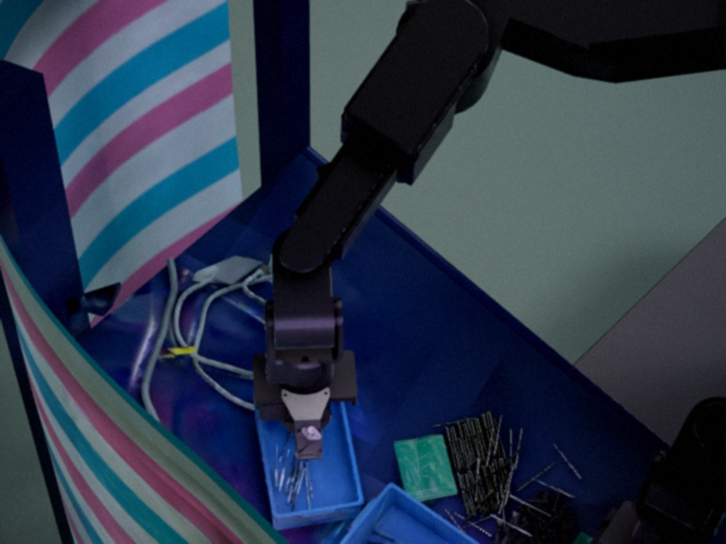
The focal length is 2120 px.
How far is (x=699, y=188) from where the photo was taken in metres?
3.250

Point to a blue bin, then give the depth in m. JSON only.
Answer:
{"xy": [338, 467], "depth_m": 2.192}

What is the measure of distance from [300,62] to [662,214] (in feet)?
3.657

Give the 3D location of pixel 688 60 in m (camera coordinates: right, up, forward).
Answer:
(0.324, 0.211, 2.108)

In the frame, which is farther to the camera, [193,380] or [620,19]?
[193,380]

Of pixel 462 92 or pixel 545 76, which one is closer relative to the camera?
pixel 462 92

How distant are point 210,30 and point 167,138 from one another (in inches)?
6.69

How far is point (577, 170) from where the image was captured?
326.2 cm

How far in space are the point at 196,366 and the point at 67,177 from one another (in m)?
0.267

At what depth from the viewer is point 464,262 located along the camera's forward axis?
3177 millimetres

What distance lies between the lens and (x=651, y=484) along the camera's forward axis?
6.105 ft

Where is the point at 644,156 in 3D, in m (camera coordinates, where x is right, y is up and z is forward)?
(0.436, 0.179, 3.277)

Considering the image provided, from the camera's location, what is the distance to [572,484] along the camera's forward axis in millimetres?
2190

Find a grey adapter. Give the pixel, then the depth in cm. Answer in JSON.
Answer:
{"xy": [238, 271], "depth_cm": 230.0}

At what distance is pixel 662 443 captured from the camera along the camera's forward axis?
2214mm

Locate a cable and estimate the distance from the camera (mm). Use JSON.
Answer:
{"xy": [207, 303], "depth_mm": 2282}

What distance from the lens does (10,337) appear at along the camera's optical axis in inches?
88.49

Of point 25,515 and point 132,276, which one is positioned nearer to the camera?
point 132,276

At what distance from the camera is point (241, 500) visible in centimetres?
170.6

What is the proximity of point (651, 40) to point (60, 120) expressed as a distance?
0.628 meters
